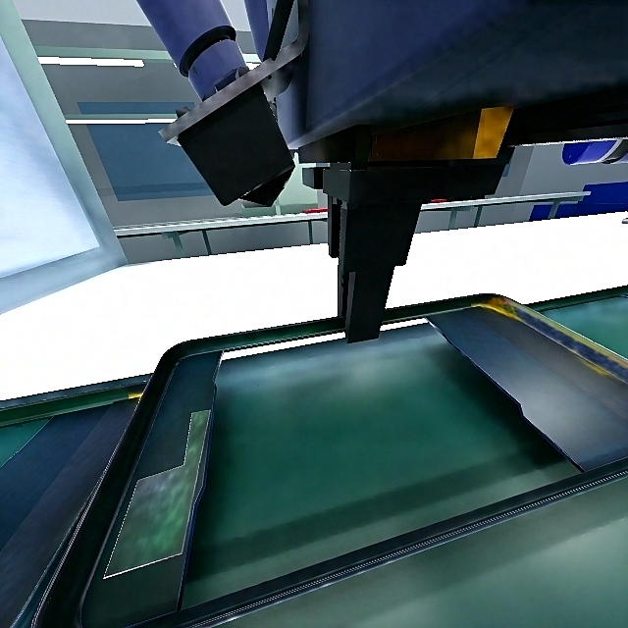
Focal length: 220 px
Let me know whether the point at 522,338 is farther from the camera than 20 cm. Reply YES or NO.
NO.

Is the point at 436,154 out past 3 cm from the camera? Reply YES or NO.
YES.

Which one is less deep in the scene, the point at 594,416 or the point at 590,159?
point at 594,416

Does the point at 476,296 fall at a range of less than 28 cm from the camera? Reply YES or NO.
YES.

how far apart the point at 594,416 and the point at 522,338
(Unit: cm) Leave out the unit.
4

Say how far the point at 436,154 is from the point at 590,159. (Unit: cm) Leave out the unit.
54

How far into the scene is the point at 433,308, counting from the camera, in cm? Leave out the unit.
11

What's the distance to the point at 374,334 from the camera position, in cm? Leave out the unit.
10

